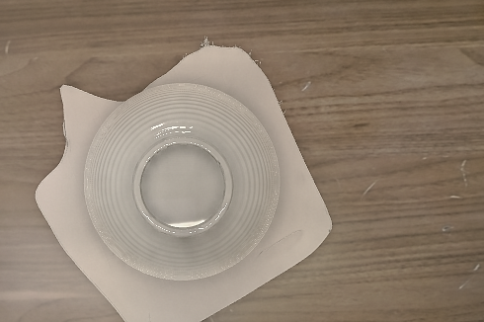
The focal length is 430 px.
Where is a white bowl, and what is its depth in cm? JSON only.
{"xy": [220, 178], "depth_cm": 25.1}
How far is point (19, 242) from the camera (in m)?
0.310
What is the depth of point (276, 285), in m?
0.312
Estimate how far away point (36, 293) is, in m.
0.307
